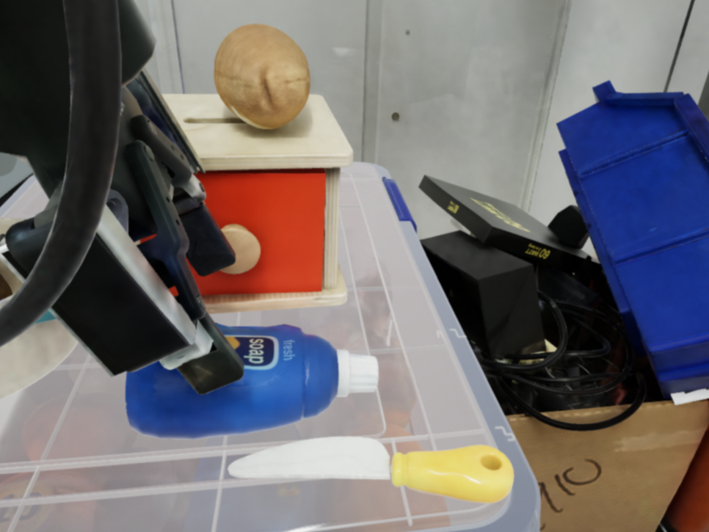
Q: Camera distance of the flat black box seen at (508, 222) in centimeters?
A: 67.5
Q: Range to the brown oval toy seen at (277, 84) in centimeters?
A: 31.7
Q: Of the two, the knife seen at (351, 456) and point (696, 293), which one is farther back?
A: point (696, 293)
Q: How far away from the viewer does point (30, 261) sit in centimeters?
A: 15.5
